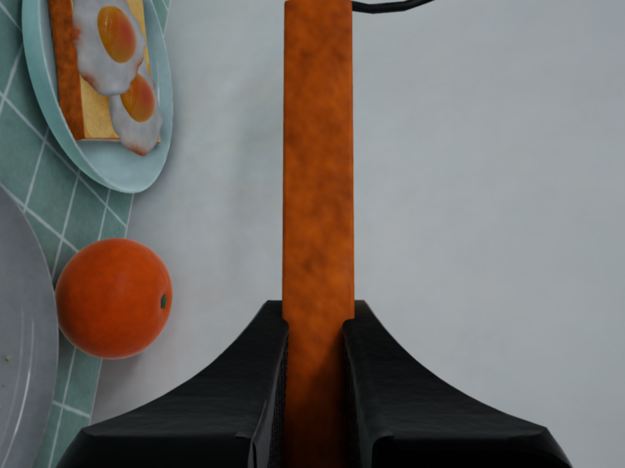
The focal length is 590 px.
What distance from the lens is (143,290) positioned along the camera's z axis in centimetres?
34.4

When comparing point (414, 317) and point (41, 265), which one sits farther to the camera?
point (414, 317)

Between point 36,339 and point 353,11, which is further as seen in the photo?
point 353,11

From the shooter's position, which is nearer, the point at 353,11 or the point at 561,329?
the point at 561,329

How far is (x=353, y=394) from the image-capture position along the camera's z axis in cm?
10.4

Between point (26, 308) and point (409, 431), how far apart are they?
0.297m

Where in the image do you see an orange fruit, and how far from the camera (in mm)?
[131,308], 339 mm

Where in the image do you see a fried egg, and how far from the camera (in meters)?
[104, 16], 0.379 meters

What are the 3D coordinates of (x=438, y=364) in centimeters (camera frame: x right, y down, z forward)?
(7.9, 8.2, 37.4)

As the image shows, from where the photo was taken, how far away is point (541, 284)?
38.6cm

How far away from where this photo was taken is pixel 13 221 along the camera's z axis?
0.987ft

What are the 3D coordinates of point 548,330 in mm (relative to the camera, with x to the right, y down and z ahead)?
(148, 61, 371)

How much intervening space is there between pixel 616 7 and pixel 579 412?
0.332 meters

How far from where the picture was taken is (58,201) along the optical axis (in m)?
0.373

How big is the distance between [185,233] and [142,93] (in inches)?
4.23

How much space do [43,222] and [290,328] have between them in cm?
28.5

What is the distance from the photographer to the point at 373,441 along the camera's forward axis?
0.069 metres

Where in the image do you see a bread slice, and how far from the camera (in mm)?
[324, 417], 117 mm

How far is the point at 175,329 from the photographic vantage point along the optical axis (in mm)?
418

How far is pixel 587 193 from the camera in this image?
1.343ft
